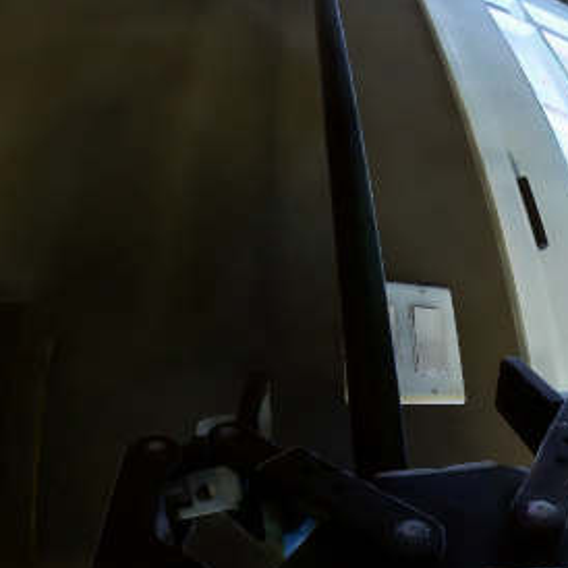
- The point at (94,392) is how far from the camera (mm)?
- 321 mm
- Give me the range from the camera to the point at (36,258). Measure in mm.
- 363 mm
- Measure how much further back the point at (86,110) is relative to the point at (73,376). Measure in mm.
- 127 mm
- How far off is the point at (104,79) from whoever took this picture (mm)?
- 478 mm
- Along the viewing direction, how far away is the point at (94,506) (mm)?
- 281 mm
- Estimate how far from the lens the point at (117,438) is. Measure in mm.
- 308 mm
